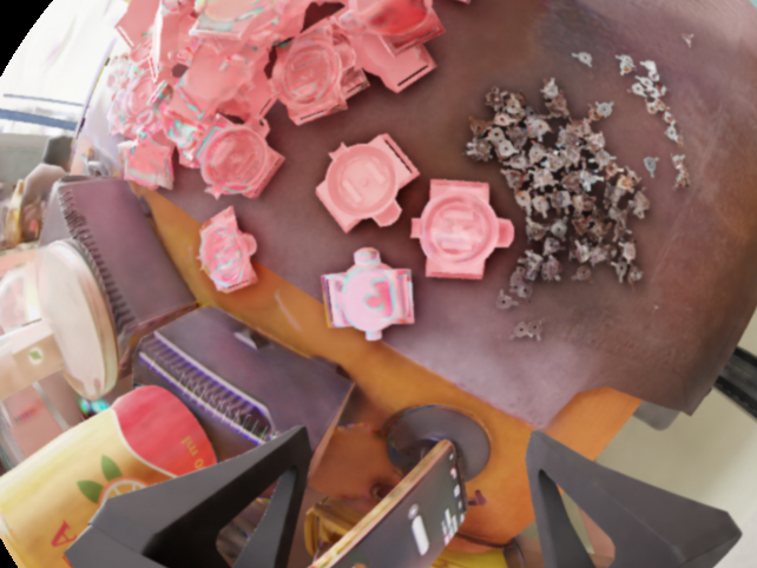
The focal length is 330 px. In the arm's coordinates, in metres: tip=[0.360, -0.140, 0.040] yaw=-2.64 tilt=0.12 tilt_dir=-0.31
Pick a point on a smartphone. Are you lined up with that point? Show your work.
Smartphone: at (418, 515)
Spot straight below the gripper: (434, 342)
Gap right in the picture ~ -0.002 m
Gap up in the picture ~ -0.068 m
Picture right, in the arm's axes = (cos(yaw), sin(yaw)) = (cos(-2.64), sin(-2.64)) = (-0.877, -0.481)
Picture up, in the arm's axes = (-sin(yaw), cos(yaw)) = (0.481, -0.877)
Move = gap right * picture right + gap up * picture up = -0.002 * (-0.877, -0.481) + (-0.068) * (0.481, -0.877) = (-0.031, 0.061) m
Goal = tip + move = (0.360, -0.140) + (-0.031, 0.061) = (0.329, -0.079) m
Length of the move = sqrt((-0.031)**2 + 0.061**2) = 0.068 m
Lined up (within 0.02 m)? 0.068 >= 0.02, so no
